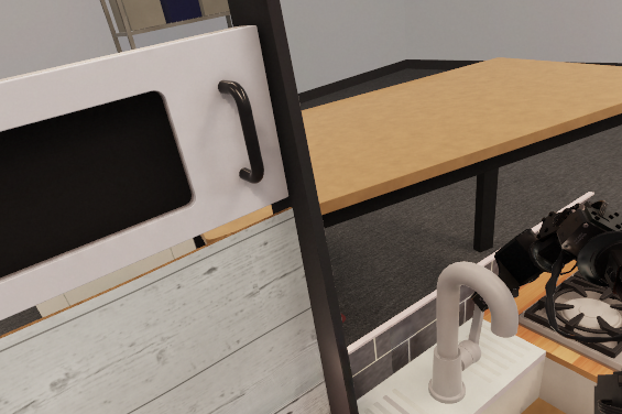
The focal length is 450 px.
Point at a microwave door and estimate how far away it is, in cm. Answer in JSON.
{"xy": [10, 208], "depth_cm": 28.4}
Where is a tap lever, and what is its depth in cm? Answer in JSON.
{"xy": [476, 328], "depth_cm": 60.8}
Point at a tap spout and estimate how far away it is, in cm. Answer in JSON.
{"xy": [445, 345], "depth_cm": 57.0}
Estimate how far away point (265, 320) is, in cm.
43.7
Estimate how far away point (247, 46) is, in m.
0.33
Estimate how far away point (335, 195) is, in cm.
77.9
